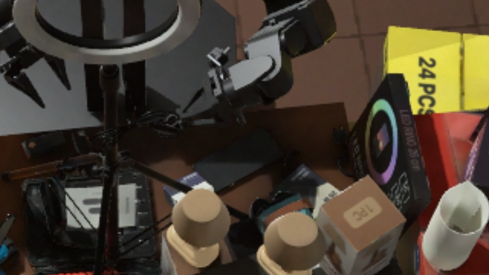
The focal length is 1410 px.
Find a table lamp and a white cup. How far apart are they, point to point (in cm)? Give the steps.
Table lamp: at (204, 236), depth: about 235.1 cm
White cup: at (462, 207), depth: about 243.8 cm
Difference in the image plane: about 45.4 cm
Depth difference = 243.8 - 235.1 = 8.7 cm
Distance = sqrt(difference in the image plane^2 + depth difference^2) = sqrt(45.4^2 + 8.7^2) = 46.2 cm
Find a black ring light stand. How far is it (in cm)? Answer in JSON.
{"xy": [68, 43], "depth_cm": 196.6}
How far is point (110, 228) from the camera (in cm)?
251.0
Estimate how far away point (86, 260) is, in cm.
266.6
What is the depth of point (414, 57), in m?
3.203
